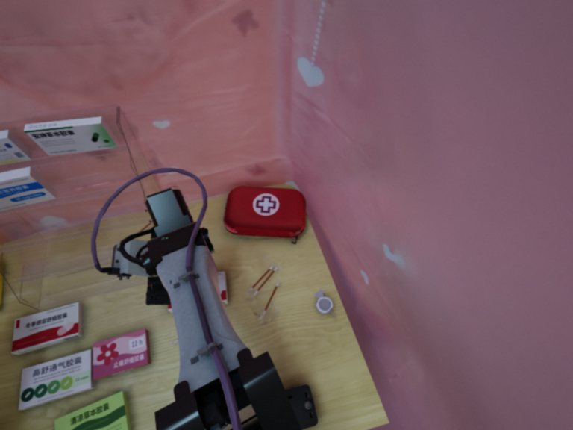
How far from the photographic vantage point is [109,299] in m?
0.72

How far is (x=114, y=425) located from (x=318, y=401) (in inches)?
15.00

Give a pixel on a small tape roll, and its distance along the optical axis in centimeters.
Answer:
(325, 304), 72.1 centimeters

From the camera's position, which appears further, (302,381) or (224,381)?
(302,381)

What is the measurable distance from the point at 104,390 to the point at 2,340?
0.25 metres

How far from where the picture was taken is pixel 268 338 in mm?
689

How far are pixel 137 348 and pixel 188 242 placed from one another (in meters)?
0.40

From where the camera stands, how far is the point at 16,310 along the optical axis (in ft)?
2.31

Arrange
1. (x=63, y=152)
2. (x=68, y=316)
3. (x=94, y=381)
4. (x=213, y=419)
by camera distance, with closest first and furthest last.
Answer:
(x=213, y=419) < (x=63, y=152) < (x=94, y=381) < (x=68, y=316)

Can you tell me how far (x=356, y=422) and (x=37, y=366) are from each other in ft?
2.08

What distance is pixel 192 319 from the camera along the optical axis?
29.6 centimetres

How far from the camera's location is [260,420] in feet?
0.77

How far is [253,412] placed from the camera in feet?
1.09

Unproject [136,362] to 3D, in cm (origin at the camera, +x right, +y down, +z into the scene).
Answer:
(-30.0, 29.4, 64.1)

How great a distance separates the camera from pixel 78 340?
0.68m

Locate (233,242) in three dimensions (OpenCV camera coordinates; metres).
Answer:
(-0.131, 0.070, 0.800)

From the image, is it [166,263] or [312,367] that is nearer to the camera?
[166,263]

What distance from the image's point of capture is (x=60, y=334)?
26.12 inches
